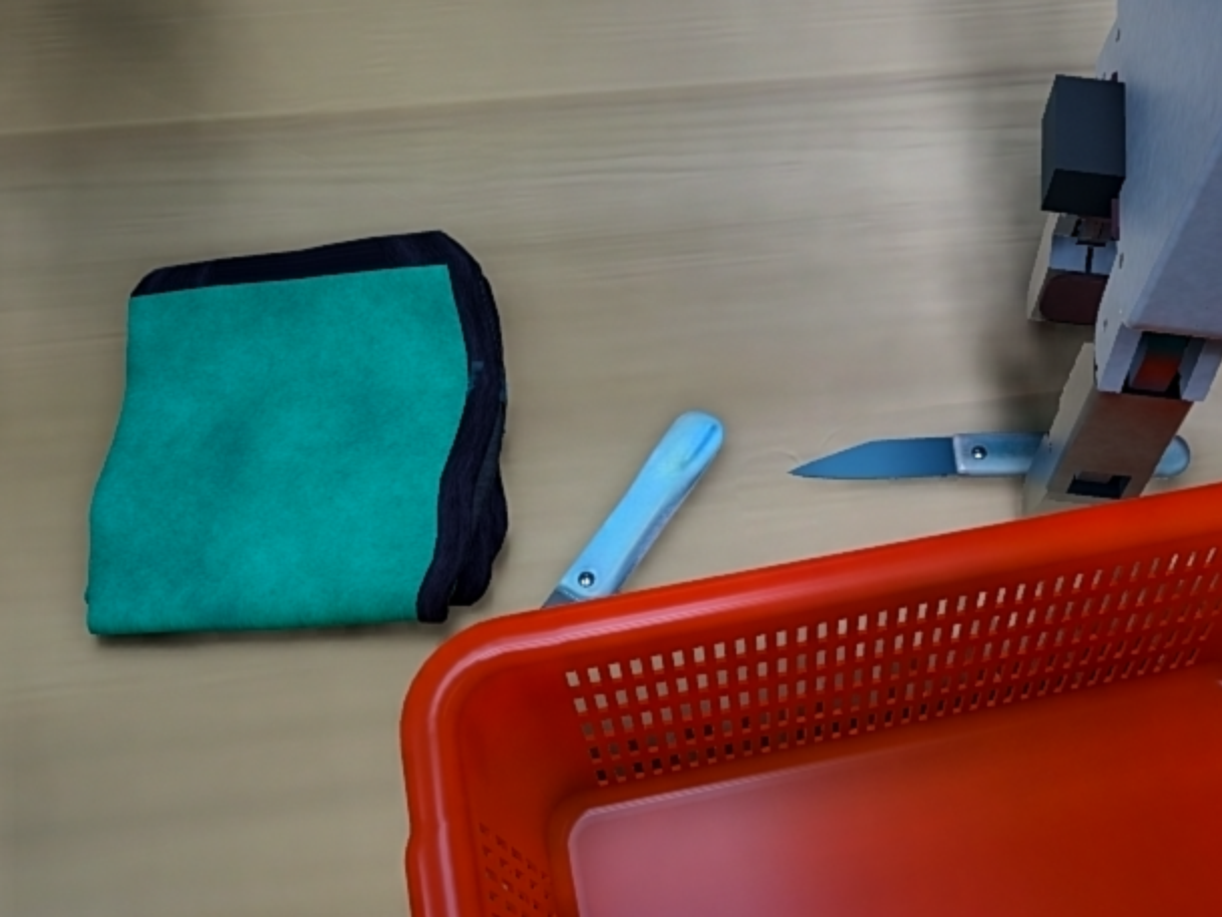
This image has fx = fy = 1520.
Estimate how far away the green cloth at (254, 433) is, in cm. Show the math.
Real span ≈ 15.7 cm
Edges: (114, 437), (505, 426)
Apparent span = √((505 − 114)² + (437 − 426)²) = 391 px
Distance from the camera = focal length × real span ÷ apparent span = 1520 × 15.7 ÷ 391 = 61.0 cm
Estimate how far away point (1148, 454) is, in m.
0.546
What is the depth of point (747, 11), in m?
0.755
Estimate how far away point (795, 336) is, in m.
0.670
